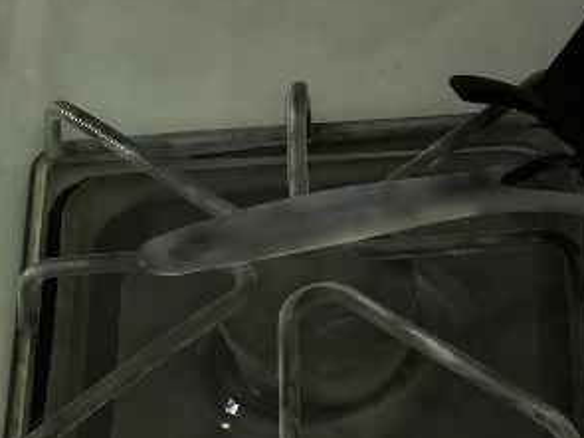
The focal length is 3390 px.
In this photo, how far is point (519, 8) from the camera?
1.420 metres

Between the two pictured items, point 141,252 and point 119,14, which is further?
point 119,14

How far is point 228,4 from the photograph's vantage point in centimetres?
144.1

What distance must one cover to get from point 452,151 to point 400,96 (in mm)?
89

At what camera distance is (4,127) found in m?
1.390

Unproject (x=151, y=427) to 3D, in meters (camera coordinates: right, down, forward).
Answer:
(-0.053, 0.079, 1.284)

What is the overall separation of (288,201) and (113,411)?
0.540 feet

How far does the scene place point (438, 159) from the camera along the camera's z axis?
1.296 m

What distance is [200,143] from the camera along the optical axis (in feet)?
4.478

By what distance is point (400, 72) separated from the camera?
1.396 m

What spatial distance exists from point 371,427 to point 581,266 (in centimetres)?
9.8

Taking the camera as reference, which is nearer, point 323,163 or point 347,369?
point 347,369

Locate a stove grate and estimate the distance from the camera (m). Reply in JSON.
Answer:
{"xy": [56, 149], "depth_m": 1.360}

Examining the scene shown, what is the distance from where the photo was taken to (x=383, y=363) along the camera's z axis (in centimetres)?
127.0

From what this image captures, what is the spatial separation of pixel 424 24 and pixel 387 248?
0.187 meters

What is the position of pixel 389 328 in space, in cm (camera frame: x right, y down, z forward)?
(3.5, 3.9, 122.7)

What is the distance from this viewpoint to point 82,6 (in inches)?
57.04

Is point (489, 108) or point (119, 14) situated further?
point (119, 14)
